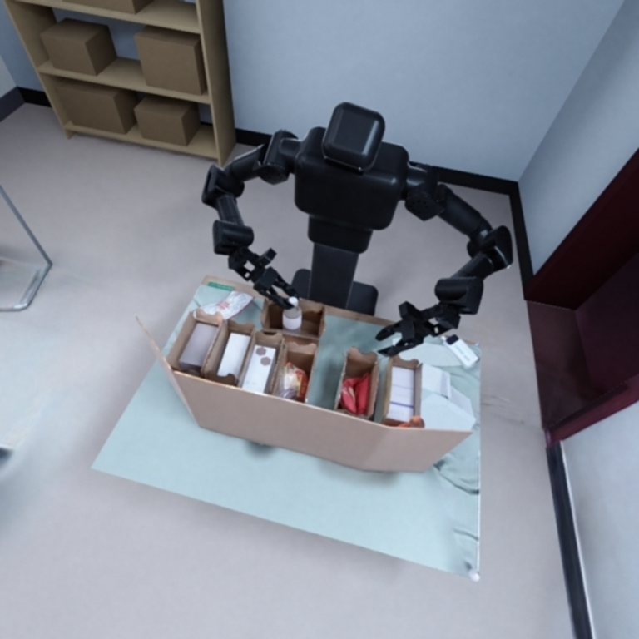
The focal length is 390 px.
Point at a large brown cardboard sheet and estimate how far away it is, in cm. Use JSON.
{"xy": [298, 431], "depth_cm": 112.3}
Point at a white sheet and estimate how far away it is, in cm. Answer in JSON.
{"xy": [430, 381], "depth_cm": 145.5}
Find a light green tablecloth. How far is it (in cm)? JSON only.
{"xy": [156, 456], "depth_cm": 125.7}
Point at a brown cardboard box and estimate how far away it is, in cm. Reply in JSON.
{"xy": [384, 396], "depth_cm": 128.2}
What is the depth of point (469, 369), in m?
1.541
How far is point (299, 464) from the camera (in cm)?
127.9
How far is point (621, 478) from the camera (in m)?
1.456
